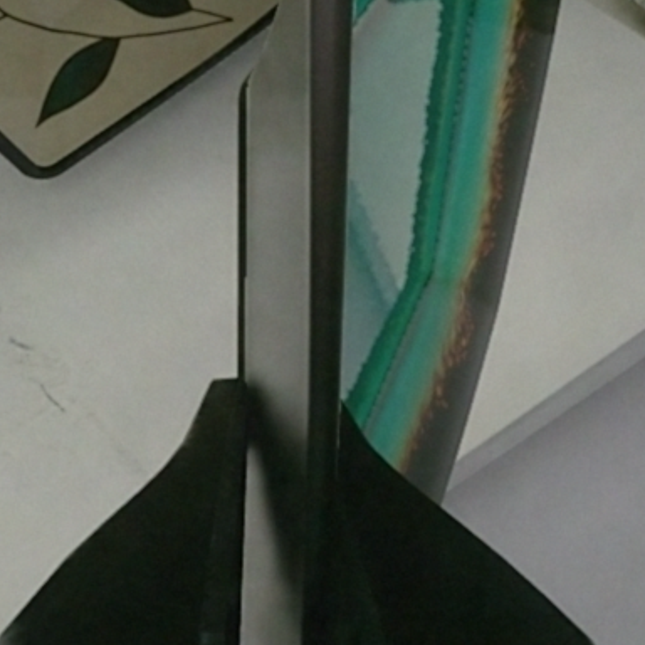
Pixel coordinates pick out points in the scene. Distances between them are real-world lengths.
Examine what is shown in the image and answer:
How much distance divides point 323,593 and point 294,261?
44 millimetres

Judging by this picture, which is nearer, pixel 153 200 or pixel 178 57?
pixel 178 57

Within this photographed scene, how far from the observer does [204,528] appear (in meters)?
0.13

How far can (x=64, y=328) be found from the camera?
0.48 meters

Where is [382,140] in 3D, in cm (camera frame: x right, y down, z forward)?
(1.0, -3.2, 19.5)

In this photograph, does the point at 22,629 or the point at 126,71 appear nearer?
the point at 22,629

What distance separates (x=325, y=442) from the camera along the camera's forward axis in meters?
0.12

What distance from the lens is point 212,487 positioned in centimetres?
14.0

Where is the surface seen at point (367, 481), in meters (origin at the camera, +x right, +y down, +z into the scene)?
(0.006, 0.020, 0.143)

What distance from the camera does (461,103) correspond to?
273 millimetres

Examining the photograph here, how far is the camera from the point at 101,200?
0.44 metres

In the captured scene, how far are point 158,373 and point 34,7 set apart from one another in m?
0.21

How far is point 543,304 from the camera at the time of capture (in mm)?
628

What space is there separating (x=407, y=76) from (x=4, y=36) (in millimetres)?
198

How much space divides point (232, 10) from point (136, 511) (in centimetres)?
28.1

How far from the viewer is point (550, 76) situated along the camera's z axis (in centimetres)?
51.6

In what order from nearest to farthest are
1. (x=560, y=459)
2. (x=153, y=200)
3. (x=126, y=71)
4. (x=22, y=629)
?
1. (x=22, y=629)
2. (x=126, y=71)
3. (x=153, y=200)
4. (x=560, y=459)
